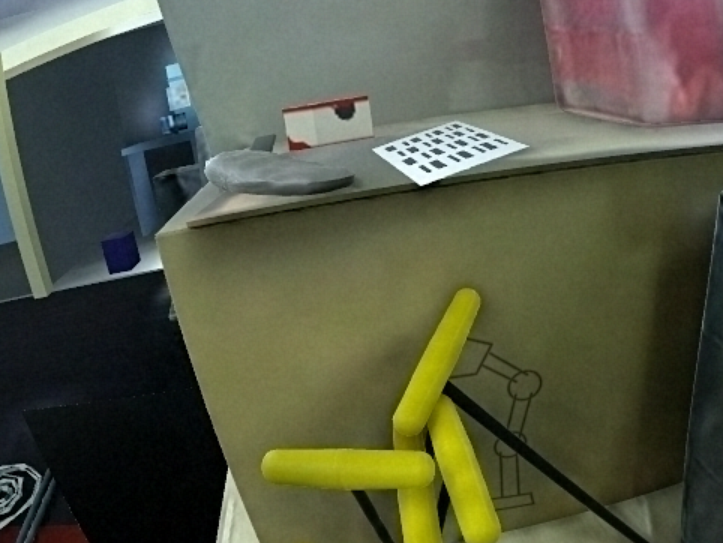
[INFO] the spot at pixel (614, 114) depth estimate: 19 inches
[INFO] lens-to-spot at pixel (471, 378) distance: 16 inches
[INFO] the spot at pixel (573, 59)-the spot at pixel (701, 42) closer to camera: the spot at pixel (701, 42)
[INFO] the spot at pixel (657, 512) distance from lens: 17 inches
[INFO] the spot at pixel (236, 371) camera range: 15 inches
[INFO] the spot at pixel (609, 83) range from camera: 18 inches
